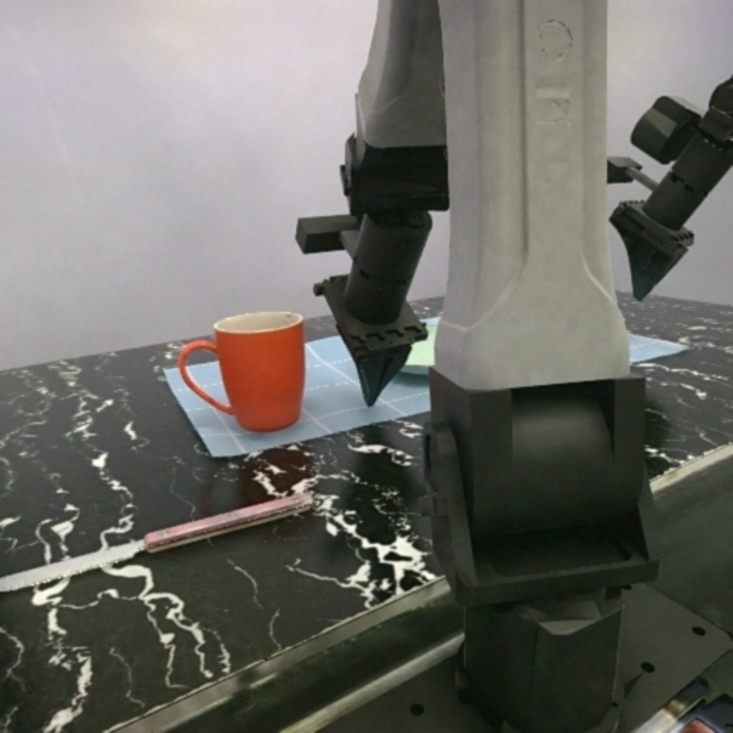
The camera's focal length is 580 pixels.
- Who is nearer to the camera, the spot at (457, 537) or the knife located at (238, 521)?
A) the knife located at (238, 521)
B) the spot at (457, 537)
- B
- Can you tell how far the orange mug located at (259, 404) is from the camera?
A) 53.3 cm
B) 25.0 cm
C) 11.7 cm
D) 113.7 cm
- A
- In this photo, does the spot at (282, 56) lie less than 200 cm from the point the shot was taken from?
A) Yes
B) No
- A
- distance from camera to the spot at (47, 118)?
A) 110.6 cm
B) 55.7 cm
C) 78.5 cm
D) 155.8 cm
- C
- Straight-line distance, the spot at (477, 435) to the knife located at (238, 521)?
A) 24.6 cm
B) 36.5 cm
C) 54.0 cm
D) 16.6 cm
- A
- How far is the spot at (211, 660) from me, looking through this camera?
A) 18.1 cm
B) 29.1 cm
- B
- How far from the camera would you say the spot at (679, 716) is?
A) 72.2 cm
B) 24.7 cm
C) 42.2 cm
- B
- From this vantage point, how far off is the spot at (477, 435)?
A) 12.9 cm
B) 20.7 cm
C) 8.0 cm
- B
